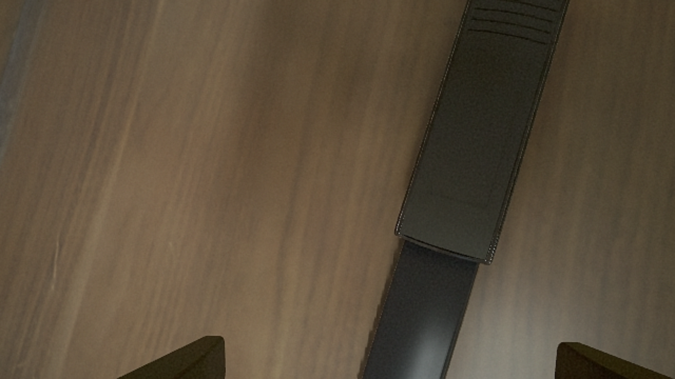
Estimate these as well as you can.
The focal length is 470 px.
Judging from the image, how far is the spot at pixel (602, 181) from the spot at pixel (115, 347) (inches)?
10 inches
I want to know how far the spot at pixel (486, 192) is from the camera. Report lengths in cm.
17 centimeters
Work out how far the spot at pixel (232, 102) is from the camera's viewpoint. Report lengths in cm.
24 centimeters
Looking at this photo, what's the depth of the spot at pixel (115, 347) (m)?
0.24 meters
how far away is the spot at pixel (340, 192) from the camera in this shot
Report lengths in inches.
9 inches
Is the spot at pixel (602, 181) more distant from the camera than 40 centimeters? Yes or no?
no
